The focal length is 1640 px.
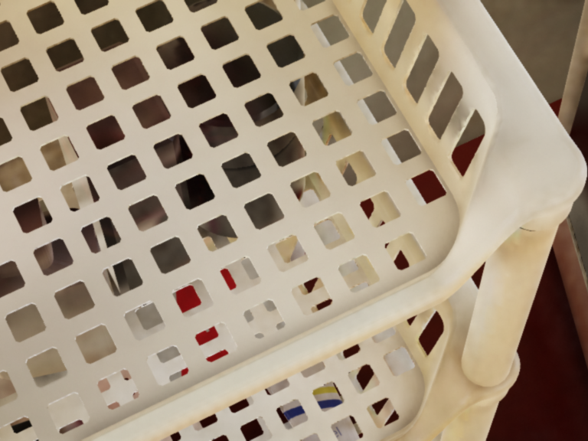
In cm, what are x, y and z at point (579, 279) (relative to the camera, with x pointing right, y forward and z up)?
(12.7, 73.3, -2.6)

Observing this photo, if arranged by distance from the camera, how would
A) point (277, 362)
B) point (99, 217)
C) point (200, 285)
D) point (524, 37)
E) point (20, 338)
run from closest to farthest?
point (277, 362) < point (99, 217) < point (20, 338) < point (200, 285) < point (524, 37)

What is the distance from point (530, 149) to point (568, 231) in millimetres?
342

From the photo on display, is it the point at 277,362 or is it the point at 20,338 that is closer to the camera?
the point at 277,362

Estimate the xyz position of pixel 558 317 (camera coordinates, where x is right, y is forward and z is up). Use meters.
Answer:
(0.124, 0.769, -0.045)

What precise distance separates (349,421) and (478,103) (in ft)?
1.00

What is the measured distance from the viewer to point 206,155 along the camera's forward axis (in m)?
0.45

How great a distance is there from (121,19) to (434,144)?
98 mm

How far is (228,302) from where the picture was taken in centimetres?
43.0

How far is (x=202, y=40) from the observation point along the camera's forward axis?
46.4 cm

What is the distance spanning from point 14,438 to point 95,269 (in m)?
0.15

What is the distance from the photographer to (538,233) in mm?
415

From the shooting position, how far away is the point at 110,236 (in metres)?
0.54

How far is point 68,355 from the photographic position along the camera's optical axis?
0.42m

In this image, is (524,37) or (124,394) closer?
(124,394)

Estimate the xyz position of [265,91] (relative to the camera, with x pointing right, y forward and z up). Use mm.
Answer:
(-8, 457, 36)

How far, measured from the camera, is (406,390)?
56.8 centimetres

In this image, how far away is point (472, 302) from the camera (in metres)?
0.54

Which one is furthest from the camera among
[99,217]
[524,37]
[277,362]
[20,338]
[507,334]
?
[524,37]

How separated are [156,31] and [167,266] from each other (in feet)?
0.42

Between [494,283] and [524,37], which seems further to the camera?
[524,37]

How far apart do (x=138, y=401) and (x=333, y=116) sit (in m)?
0.18

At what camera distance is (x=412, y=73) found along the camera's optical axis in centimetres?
72.1
